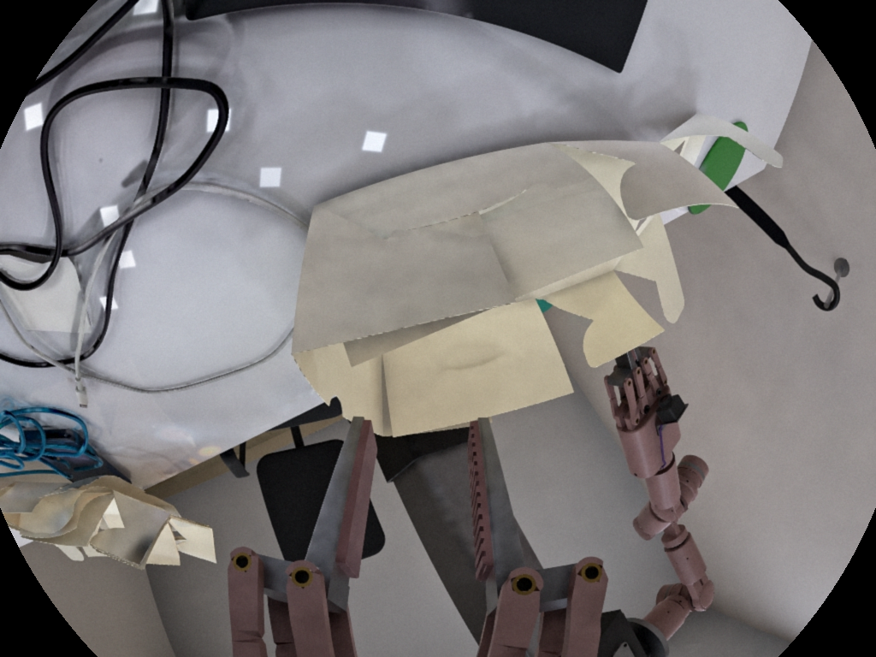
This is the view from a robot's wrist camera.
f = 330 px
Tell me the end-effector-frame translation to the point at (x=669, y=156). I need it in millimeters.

134mm right / 114mm up / 77mm forward

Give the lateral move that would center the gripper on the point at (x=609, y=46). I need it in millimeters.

103mm right

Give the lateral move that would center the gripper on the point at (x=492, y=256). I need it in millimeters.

25mm right

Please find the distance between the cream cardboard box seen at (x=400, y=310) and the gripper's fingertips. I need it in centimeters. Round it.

5cm

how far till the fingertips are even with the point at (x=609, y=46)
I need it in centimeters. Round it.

10cm

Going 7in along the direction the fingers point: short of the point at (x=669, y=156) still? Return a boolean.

false

